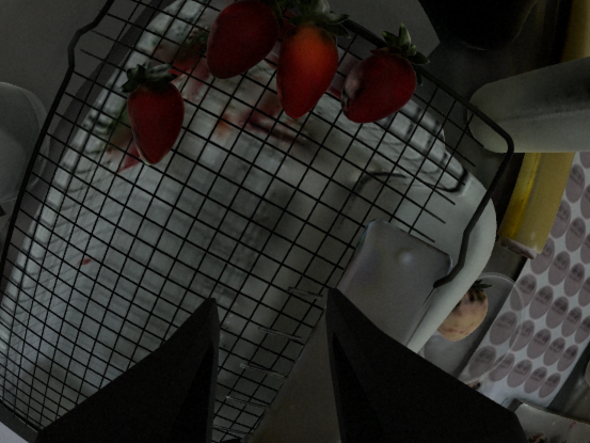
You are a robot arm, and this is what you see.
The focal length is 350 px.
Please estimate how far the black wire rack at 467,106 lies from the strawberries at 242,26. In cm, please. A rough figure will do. Best guess: 13 centimetres.
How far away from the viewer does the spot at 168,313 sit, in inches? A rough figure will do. I'd say 10 inches.
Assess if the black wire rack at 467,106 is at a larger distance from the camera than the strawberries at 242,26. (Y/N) Y.
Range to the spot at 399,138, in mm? The spot at 399,138 sits about 187 millimetres away.
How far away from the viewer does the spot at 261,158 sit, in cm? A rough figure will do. 25 centimetres or so.
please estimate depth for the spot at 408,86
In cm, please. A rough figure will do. Depth: 15 centimetres.
